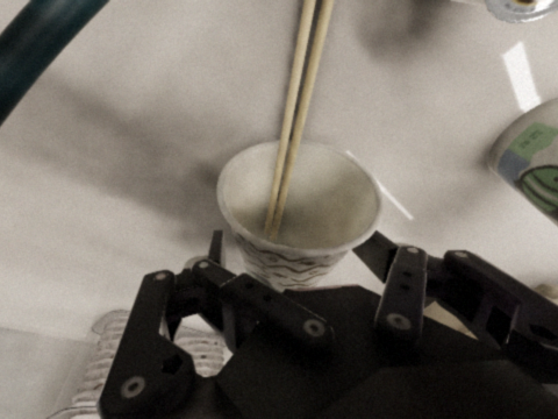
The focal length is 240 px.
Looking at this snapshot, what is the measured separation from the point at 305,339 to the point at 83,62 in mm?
162

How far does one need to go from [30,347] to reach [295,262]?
1.264 feet

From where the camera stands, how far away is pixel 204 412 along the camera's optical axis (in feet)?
0.20

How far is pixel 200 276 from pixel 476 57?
0.19m

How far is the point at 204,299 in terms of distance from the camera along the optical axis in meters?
0.11

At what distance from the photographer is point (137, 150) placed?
14.7 cm

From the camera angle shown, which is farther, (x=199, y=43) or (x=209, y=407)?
(x=199, y=43)

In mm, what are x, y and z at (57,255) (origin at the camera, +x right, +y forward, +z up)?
(-205, 194, -42)

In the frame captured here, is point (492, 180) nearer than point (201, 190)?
No

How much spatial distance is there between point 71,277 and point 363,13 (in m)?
0.32

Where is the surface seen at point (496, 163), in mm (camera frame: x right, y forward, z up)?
(154, 200, 33)

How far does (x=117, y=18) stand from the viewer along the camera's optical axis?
10.4 centimetres

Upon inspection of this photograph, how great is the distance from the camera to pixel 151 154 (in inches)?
5.94

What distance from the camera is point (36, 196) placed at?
0.15m

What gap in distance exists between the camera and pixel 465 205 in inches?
9.60

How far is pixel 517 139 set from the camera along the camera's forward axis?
0.18 meters

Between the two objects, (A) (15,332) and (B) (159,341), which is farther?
(A) (15,332)
